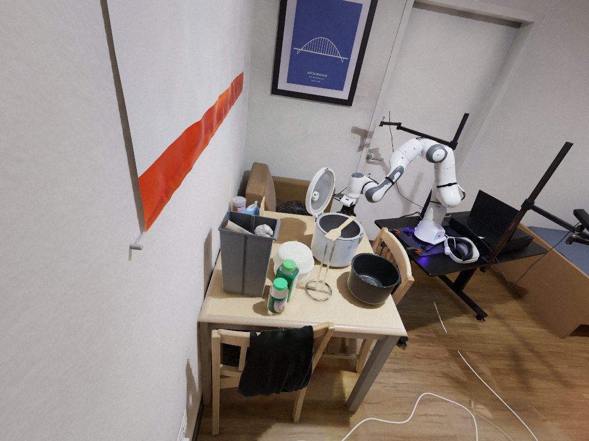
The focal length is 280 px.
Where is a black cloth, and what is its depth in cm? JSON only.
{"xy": [278, 354], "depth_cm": 102.4}
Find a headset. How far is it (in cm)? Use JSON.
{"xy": [471, 251], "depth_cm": 180.6}
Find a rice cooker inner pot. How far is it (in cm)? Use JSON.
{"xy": [376, 275], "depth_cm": 149.5}
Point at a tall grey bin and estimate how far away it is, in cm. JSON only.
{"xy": [247, 276], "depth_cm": 122.1}
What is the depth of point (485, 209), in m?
2.09
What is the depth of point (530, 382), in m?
2.02
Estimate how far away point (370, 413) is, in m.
1.68
